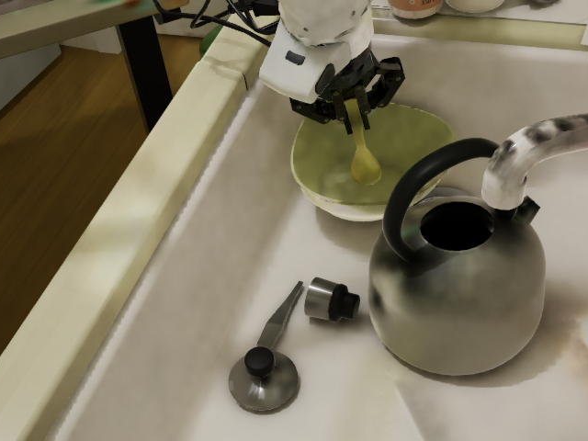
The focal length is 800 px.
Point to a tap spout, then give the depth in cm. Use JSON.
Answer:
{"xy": [579, 131], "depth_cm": 48.8}

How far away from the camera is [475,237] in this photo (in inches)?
32.60

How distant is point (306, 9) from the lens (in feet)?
2.39

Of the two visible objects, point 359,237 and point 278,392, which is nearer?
point 278,392

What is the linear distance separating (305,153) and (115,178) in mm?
1317

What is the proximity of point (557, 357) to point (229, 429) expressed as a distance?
0.34m

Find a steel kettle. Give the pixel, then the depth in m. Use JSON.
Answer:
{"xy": [432, 301], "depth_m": 0.759}

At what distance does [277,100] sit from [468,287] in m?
0.36

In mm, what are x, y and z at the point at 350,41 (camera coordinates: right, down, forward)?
(55, -174, 780)

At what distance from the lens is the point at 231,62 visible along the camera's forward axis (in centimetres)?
93.0

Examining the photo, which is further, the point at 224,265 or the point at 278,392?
the point at 224,265

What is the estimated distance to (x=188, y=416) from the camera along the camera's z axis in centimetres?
80.9

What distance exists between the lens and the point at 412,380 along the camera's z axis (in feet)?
2.70

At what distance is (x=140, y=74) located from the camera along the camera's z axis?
4.975 feet

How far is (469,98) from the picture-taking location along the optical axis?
0.99 metres

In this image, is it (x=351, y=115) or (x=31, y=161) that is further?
(x=31, y=161)

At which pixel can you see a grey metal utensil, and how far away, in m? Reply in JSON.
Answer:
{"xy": [277, 324], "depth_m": 0.877}

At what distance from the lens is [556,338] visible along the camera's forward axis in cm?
84.3

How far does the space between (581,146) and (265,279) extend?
1.654ft

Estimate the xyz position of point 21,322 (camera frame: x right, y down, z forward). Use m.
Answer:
(-0.645, 0.240, 1.890)
